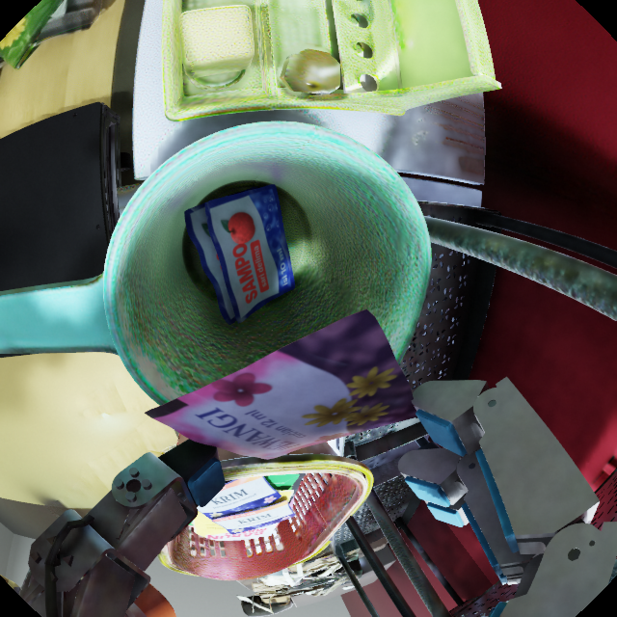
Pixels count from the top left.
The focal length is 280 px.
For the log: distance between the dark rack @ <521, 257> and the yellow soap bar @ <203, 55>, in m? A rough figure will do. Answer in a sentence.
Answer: The real-world distance between the dark rack @ <521, 257> and the yellow soap bar @ <203, 55> is approximately 0.20 m.
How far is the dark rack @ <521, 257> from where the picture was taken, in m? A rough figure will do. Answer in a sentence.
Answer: The camera is separated from the dark rack @ <521, 257> by 0.09 m.
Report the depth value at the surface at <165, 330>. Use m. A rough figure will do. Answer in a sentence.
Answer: From the viewpoint of this photo, the surface at <165, 330> is 0.15 m away.
